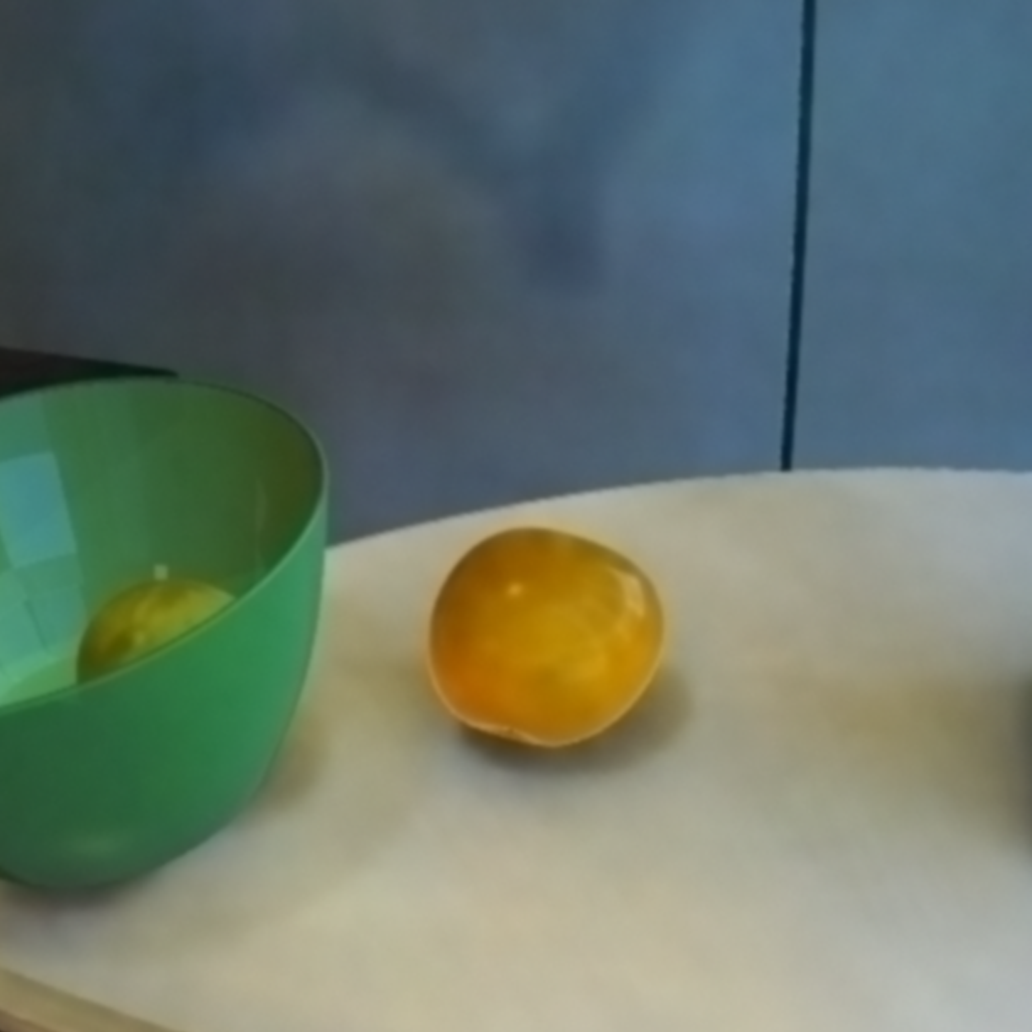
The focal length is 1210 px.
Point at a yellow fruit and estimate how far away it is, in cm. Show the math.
Position in the image: (568, 649)
Edge pixels: (435, 601), (653, 673)
Size in the image = √((653 - 435)² + (673 - 601)²) = 230 px
Physical size ≈ 5.8 cm
Distance = focal length · physical size / size in the image = 1210 · 5.8 / 230 = 30.5 cm
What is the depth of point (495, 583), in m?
0.29
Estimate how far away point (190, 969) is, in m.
0.26
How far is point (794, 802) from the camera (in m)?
0.30
